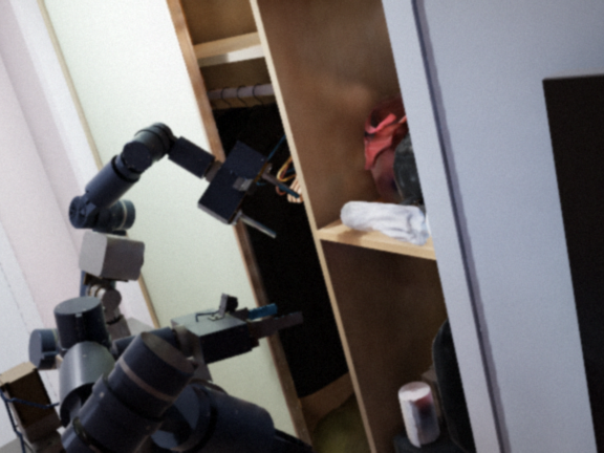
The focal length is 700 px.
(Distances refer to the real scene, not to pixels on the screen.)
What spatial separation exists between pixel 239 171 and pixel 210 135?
0.742ft

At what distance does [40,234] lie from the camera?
2.729 metres

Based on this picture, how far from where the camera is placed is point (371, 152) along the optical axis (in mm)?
1538

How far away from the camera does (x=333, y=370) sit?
2.153m

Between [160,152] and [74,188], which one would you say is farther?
[74,188]

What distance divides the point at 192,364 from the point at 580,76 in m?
0.548

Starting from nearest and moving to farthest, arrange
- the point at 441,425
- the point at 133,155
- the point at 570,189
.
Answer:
the point at 570,189
the point at 133,155
the point at 441,425

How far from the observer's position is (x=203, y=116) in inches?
64.01

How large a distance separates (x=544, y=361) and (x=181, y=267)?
4.089 feet

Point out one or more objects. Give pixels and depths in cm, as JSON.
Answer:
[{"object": "closet rail", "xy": [213, 95], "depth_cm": 213.6}]

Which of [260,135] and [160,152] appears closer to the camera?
[160,152]

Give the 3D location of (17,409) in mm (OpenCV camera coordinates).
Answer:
(-460, 295, 1127)

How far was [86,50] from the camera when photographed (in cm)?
200.2

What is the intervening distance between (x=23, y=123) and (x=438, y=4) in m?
2.087

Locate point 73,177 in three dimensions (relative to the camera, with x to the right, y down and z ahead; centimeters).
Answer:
(-81.1, -17.3, 248.5)

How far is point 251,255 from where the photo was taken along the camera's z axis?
174.9 cm

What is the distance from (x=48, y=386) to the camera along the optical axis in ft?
9.123

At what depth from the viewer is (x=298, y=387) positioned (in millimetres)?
2109
